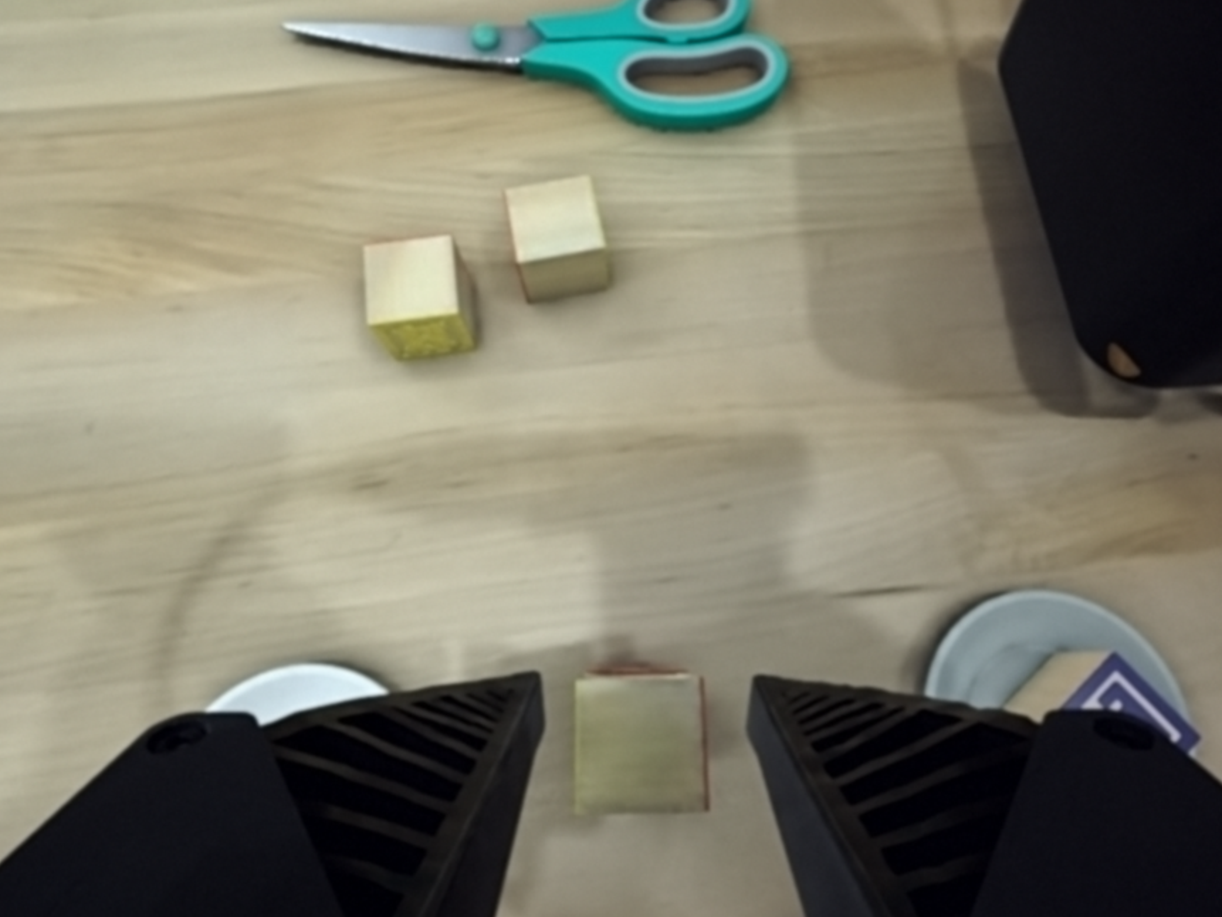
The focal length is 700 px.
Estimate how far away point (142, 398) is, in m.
0.246
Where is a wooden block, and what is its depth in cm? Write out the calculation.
Position in the image: (558, 253)
Endpoints: (547, 181), (568, 297)
Apparent size = sqrt((568 - 547)^2 + (297 - 181)^2) = 118 px
Actual size: about 4.0 cm
Distance from the camera = focal length * actual size / apparent size = 700 * 4.0 / 118 = 23.7 cm
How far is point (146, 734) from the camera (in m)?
0.087
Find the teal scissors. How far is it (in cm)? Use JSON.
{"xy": [626, 29], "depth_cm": 28.3}
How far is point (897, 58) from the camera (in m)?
0.293
